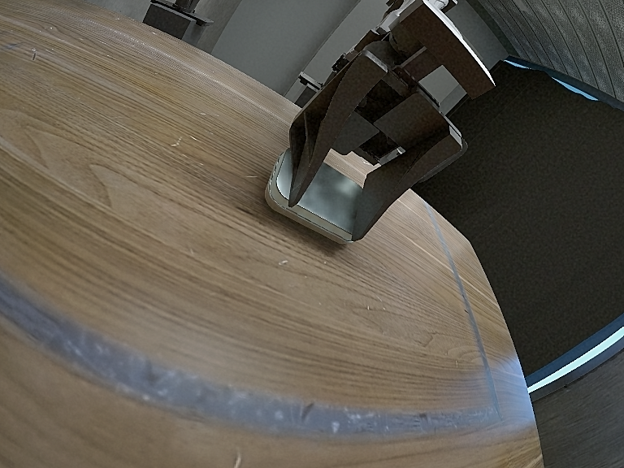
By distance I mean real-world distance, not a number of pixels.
Please estimate how far the point at <287, 409> lies from the point at <197, 195>. ~15.0 cm
Tell me how far it is between the point at <375, 455> and the point at <302, 445>. ~5.6 cm
Does the point at <197, 195> appear closer to the camera than the point at <375, 455> in this picture? Return a boolean. False
the depth at the point at <287, 409>? ~12.4 cm
Which is the far one, the point at <302, 445> or the point at <212, 284>? The point at <212, 284>
